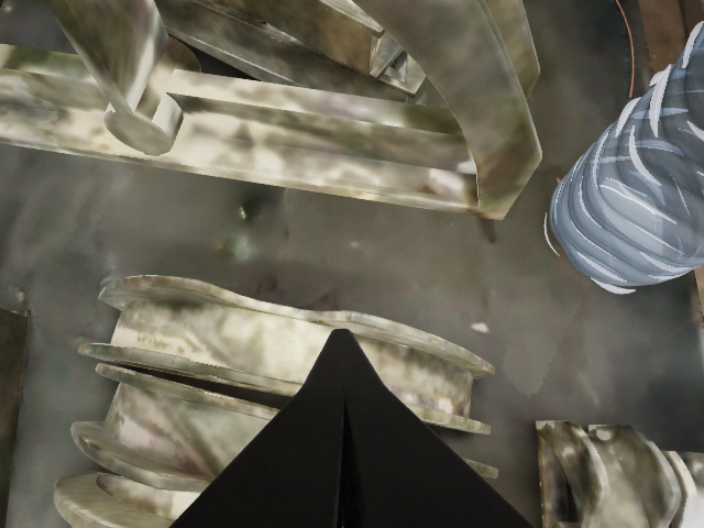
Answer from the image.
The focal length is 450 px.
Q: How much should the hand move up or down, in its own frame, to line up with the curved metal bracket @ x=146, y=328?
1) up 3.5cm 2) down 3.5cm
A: 2
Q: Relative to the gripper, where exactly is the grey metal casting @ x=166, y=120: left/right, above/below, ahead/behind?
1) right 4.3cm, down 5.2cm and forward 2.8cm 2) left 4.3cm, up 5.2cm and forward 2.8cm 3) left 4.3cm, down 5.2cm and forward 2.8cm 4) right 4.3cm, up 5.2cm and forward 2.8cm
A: 2
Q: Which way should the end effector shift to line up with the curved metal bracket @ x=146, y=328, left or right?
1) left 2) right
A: 1
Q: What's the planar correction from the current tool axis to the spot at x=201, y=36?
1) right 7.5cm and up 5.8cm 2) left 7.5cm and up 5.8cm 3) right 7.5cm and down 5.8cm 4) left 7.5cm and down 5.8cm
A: 2
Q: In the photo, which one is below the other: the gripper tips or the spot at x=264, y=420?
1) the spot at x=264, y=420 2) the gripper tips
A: 1
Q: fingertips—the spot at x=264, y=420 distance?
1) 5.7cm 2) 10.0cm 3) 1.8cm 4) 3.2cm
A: 1
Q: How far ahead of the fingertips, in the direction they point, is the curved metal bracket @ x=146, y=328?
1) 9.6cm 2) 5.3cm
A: 2
